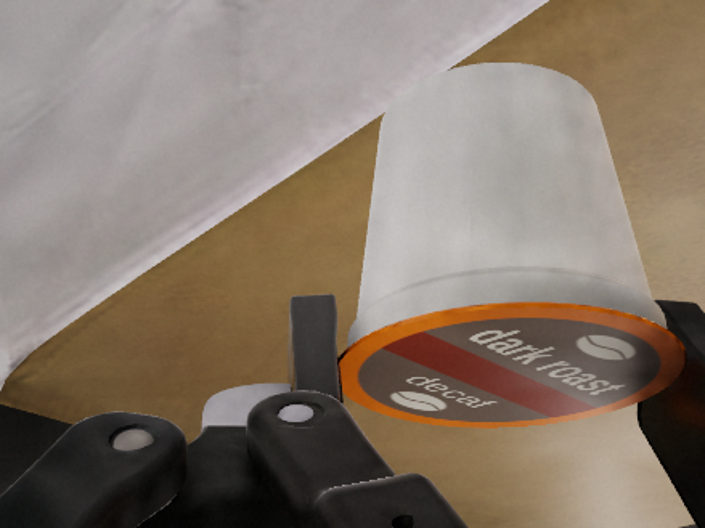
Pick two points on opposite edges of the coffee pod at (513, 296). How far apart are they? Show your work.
True size ~ 5.8 cm
Edge pixels: (513, 62), (513, 426)
Apparent size = 426 - 62 = 364 px
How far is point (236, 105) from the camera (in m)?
0.399
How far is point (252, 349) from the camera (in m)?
0.588
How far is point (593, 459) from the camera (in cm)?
73.9
